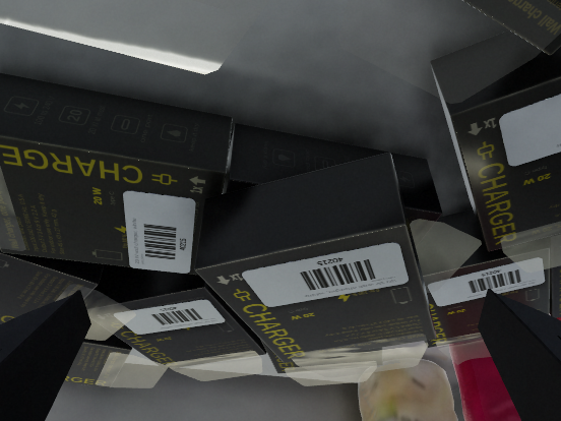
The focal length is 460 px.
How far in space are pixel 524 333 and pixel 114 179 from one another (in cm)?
14.5

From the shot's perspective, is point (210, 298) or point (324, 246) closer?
point (324, 246)

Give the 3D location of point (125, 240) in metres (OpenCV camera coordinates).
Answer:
(-0.067, 0.013, 0.205)

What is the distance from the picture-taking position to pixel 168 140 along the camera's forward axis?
17.5 cm

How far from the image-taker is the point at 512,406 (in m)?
0.274

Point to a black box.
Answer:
(310,258)

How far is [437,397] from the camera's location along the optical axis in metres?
0.365

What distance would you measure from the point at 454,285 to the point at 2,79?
8.63 inches

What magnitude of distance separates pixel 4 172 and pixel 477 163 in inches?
6.81

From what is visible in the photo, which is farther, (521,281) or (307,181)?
(521,281)

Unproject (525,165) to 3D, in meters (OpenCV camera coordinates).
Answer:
(0.092, -0.017, 0.167)

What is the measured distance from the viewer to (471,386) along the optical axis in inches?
11.44

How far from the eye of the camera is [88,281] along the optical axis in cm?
23.1

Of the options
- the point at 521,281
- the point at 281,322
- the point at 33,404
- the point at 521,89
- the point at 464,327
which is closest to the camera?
the point at 33,404

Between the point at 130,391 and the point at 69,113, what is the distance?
285 mm

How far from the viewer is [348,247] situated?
5.93 inches

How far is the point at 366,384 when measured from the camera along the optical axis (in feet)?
1.277

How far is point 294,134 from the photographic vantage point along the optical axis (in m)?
0.199
